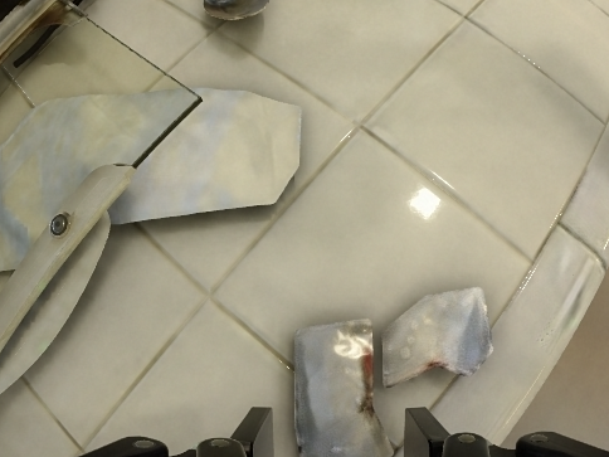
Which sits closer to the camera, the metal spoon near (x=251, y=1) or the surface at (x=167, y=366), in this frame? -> That would be the surface at (x=167, y=366).
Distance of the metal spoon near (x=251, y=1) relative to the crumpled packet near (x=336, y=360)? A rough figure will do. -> Straight line: 21 cm.
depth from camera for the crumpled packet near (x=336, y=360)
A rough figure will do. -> That's 16 cm.
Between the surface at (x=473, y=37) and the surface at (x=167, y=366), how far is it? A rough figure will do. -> Somewhere around 25 cm.
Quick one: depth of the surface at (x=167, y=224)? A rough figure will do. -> Approximately 19 cm.
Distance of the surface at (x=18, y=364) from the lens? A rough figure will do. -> I'd say 15 cm.
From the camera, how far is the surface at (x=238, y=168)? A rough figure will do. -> 18 cm, roughly.
